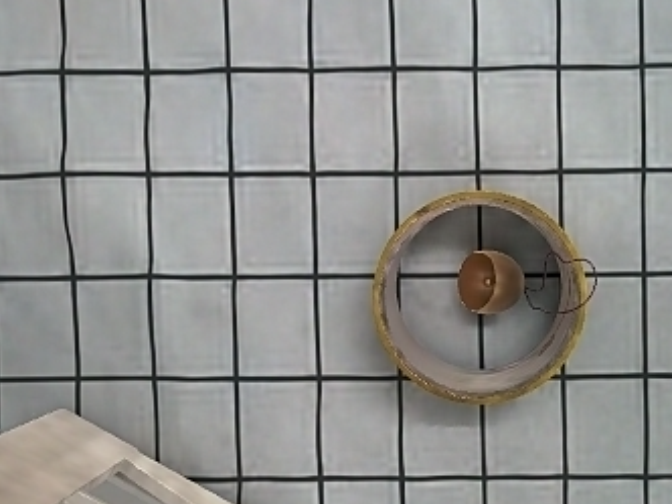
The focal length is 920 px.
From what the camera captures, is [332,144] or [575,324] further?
[332,144]

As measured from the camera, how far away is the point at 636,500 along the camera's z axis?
42.0 cm

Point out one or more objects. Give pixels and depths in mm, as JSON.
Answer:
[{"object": "yellow tape roll", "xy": [478, 387], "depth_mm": 383}]

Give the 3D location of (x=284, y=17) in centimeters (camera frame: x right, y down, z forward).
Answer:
(-2.3, -10.9, 43.6)

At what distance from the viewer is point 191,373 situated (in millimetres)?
449

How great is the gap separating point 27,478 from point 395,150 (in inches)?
8.14

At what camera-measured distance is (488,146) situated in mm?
424

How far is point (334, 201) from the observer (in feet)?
1.429

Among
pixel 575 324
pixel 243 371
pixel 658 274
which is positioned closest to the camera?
pixel 575 324

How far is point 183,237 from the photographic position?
447mm

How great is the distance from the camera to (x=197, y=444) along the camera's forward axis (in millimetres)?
450

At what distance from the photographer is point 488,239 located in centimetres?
42.6

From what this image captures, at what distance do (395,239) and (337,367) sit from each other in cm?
9.0

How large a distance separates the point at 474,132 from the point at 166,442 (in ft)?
0.678

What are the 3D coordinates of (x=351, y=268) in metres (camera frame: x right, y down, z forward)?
(0.008, 0.008, 0.436)

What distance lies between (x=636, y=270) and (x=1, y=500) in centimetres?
28.0

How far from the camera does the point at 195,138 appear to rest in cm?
44.4
